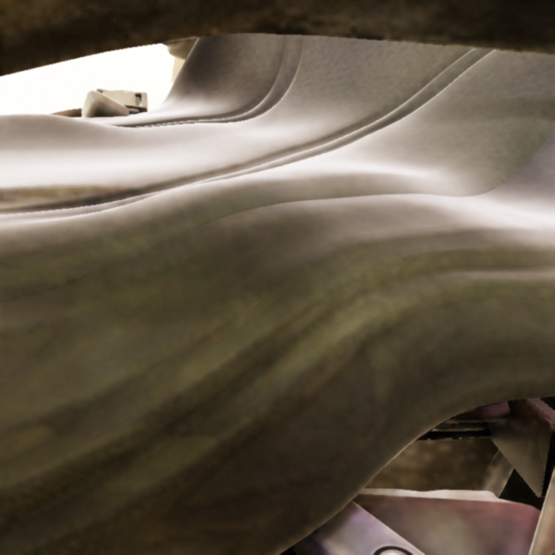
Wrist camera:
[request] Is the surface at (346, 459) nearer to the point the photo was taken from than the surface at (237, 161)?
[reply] yes
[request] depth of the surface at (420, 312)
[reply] I'd estimate 3.2 in.
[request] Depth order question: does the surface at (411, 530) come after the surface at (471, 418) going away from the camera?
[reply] no
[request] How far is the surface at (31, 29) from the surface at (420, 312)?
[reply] I'd say 3.2 in.
